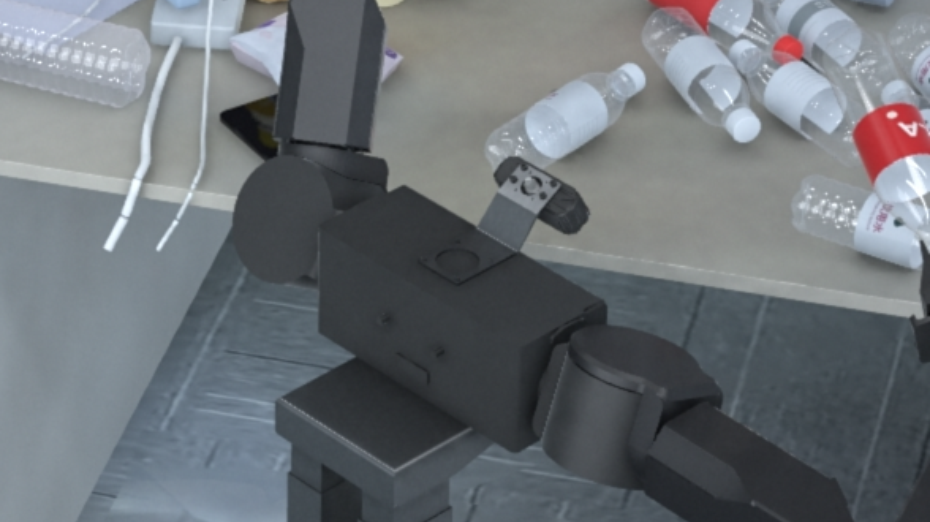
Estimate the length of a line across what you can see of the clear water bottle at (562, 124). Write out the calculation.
Physical size ≈ 5.8 cm
Edge pixels: (545, 97), (577, 147)
Size in the image = √((577 − 545)² + (147 − 97)²) = 59 px
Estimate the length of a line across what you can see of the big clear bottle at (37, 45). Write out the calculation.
Physical size ≈ 8.2 cm
Edge pixels: (28, 86), (47, 8)
Size in the image = √((47 − 28)² + (86 − 8)²) = 80 px
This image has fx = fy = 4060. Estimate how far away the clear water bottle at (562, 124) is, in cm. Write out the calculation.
Distance from the camera = focal length × physical size / size in the image = 4060 × 5.8 / 59 = 399.1 cm
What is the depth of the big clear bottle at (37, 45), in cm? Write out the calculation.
Distance from the camera = focal length × physical size / size in the image = 4060 × 8.2 / 80 = 416.1 cm
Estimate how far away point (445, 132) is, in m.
4.072
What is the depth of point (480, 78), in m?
4.157
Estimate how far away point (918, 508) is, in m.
3.339
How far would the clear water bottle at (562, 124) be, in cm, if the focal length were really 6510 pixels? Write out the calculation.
Distance from the camera = focal length × physical size / size in the image = 6510 × 5.8 / 59 = 640.0 cm
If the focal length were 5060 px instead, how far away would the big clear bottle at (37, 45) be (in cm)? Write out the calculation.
Distance from the camera = focal length × physical size / size in the image = 5060 × 8.2 / 80 = 518.6 cm
